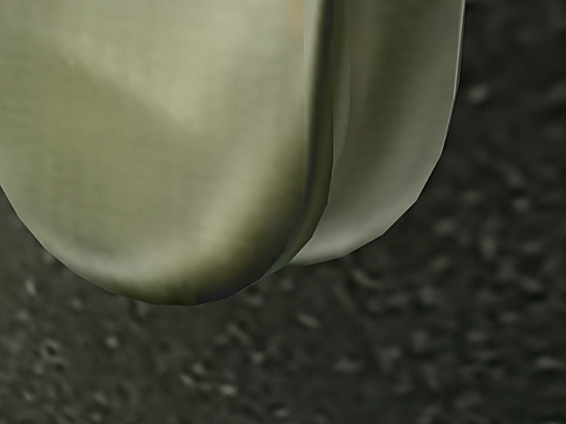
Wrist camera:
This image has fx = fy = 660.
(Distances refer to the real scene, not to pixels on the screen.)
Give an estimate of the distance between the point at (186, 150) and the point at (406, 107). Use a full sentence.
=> From the point at (186, 150) to the point at (406, 107) it is 5.0 cm.
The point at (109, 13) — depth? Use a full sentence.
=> The photo places the point at (109, 13) at a depth of 10.4 cm.
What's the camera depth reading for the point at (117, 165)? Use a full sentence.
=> The point at (117, 165) lies at roughly 11.5 cm from the camera.
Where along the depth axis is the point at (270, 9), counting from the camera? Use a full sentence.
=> The point at (270, 9) lies at roughly 9.5 cm from the camera.
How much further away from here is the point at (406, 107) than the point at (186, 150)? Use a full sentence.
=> Depth-wise, the point at (406, 107) exceeds the point at (186, 150) by 2.6 cm.
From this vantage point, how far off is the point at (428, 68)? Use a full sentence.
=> Looking through the camera, the point at (428, 68) is about 13.1 cm away.
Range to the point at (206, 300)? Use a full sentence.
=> The point at (206, 300) is at a depth of 12.1 cm.
